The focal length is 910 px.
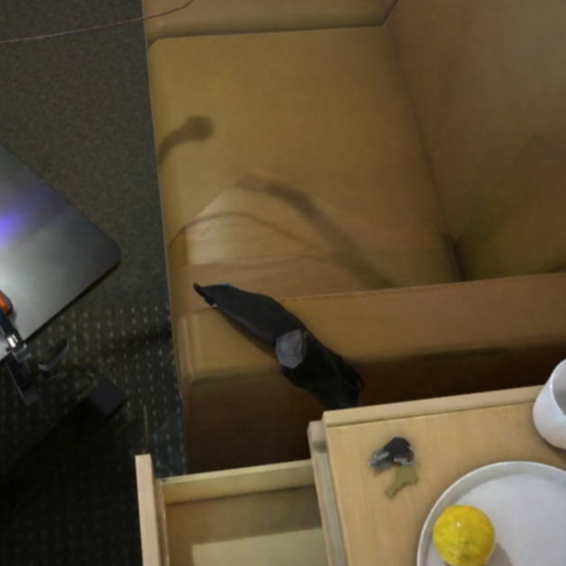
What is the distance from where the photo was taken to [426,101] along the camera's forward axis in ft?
5.527

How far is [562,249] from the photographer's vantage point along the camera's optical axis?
1.303 meters

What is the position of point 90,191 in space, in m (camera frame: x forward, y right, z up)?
(2.136, -0.455, 0.215)

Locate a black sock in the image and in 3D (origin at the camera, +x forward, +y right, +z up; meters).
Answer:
(258, 313), at (1.197, -0.033, -0.040)

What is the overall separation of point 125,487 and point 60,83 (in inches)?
42.00

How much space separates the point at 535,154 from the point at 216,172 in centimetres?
56.1

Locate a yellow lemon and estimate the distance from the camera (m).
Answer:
[472,547], 0.984 m

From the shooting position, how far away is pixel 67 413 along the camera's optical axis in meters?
1.799

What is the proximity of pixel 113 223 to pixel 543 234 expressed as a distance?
1.088 metres

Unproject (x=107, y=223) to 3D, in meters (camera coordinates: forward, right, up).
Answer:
(2.096, -0.407, 0.138)

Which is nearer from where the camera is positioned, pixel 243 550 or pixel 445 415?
pixel 445 415

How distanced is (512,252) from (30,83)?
140.2 centimetres

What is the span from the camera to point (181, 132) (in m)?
1.669

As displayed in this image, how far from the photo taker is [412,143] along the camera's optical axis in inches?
66.53

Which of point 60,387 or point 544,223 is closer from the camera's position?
point 544,223

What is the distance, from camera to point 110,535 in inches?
68.78

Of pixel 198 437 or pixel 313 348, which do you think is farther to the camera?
pixel 198 437

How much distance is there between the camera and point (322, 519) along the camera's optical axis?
3.596 ft

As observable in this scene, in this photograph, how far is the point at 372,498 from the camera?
107.2 cm
